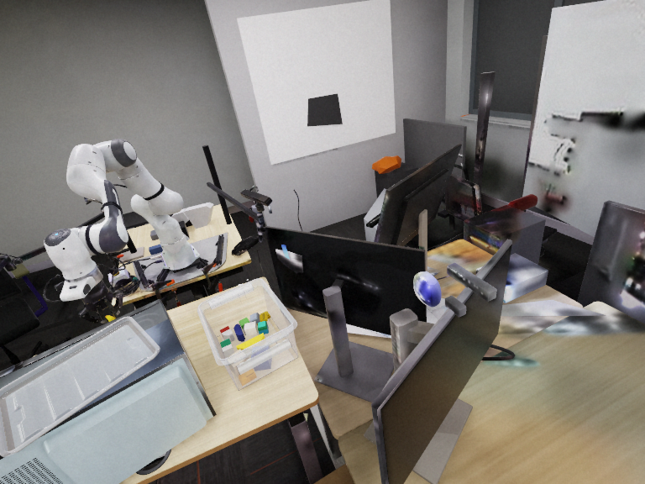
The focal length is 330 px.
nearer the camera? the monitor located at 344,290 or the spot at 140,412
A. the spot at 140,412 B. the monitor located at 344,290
A. the spot at 140,412
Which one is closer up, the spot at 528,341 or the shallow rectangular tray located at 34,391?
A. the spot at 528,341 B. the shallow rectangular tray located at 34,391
B. the shallow rectangular tray located at 34,391
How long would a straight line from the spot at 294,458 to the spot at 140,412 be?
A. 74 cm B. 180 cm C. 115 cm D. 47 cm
C. 115 cm
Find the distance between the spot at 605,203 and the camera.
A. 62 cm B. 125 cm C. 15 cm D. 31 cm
B. 125 cm
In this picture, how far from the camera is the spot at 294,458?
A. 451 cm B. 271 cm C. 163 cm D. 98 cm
C. 163 cm
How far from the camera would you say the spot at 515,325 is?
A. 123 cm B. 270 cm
A. 123 cm
